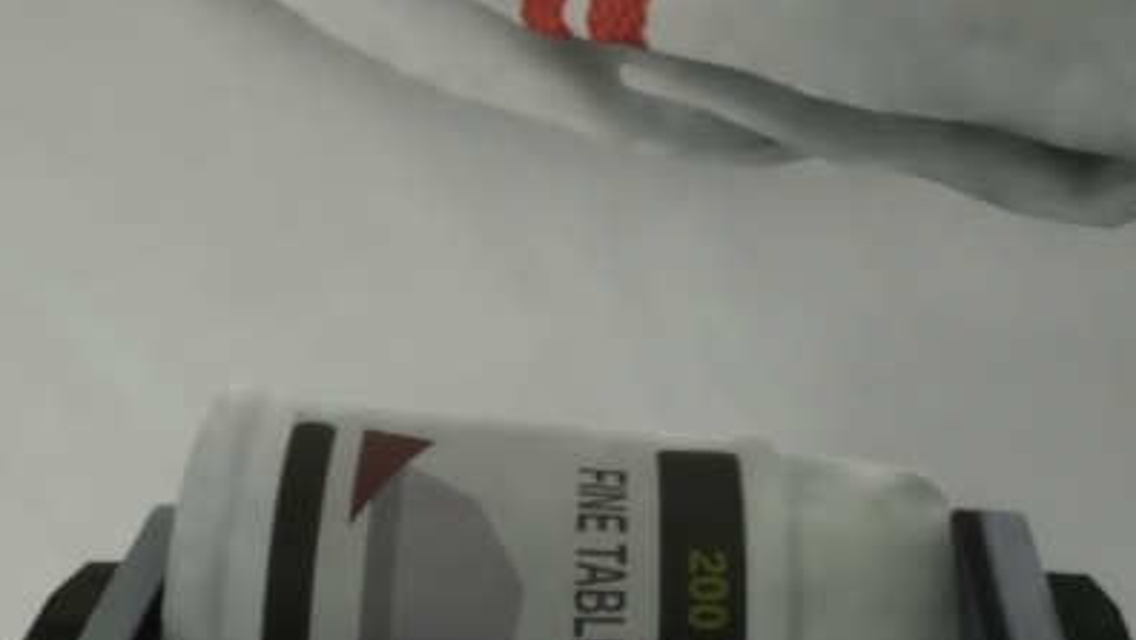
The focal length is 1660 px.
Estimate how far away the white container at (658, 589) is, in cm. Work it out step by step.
True span ≈ 6.7 cm
Opposite edges: (164, 624), (957, 624)
Span in pixels = 957 − 164 = 793 px
Distance from the camera = focal length × true span / span in pixels = 1660 × 6.7 / 793 = 14.0 cm
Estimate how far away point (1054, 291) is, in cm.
25.7
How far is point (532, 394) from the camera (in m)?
0.278
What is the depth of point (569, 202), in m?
0.263
